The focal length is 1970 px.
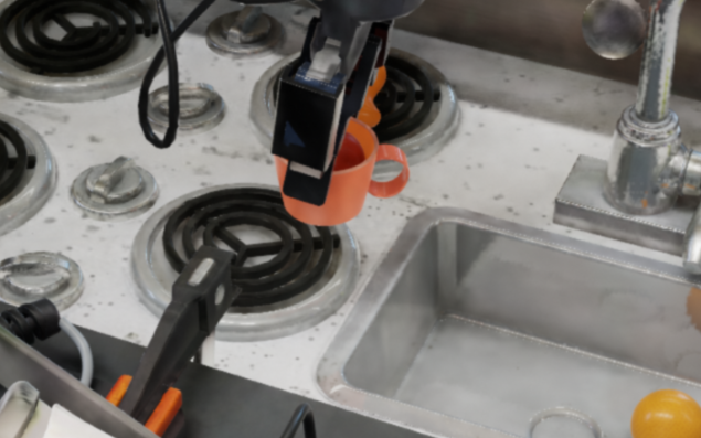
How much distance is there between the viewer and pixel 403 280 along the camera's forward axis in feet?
3.78

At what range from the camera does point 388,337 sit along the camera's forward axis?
1144 mm

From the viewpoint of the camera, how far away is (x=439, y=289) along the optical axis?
1.21 m

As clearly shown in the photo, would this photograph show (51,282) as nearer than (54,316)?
No

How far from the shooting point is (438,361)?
1.19 m

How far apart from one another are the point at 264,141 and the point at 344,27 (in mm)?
273

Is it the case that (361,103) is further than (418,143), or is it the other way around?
(418,143)

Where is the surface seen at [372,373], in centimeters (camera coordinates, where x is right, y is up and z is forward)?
(1.3, -8.9, 112.9)

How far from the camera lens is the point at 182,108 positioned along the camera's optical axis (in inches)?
49.48

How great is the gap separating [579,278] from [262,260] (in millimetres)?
190

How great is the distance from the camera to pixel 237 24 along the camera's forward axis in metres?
1.32

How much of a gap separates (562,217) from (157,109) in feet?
0.90

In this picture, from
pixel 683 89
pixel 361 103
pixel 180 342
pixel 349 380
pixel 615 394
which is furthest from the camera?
pixel 683 89

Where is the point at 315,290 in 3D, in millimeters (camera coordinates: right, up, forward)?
(-20, -41, 1129)

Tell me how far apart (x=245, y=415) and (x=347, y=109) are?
8.62 inches

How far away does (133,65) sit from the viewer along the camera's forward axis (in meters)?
1.29

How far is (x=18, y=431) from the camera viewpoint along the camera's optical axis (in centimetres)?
61.9
